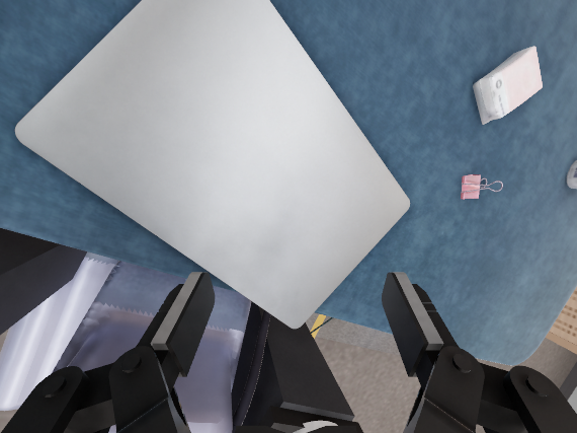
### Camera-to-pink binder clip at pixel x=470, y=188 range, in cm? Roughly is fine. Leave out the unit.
31

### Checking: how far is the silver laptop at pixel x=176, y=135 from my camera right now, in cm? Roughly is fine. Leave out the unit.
20

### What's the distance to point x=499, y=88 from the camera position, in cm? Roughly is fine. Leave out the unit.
27

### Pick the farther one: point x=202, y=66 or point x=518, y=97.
point x=518, y=97

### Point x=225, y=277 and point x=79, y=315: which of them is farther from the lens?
point x=79, y=315

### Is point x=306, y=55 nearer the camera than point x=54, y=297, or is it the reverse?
point x=306, y=55

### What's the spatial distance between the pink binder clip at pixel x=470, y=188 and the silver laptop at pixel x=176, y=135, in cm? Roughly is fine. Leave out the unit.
36

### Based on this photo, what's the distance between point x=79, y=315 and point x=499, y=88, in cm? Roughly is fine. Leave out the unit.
86

